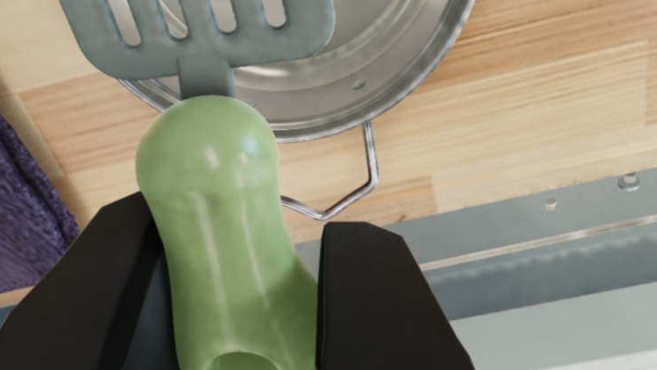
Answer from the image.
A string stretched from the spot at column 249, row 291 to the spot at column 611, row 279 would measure 45.3 cm.
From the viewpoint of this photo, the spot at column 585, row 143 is 19.6 cm away.
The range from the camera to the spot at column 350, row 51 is 17.6 cm.
